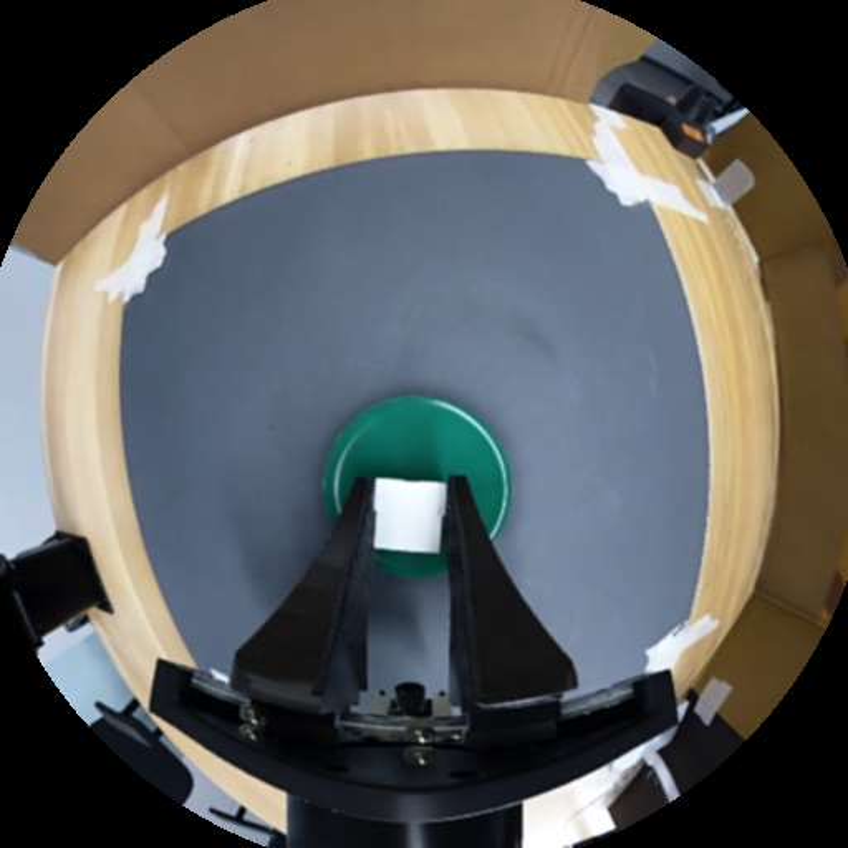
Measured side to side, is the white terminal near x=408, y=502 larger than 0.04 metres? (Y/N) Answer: N.
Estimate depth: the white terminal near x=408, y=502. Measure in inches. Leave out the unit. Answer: 4.0
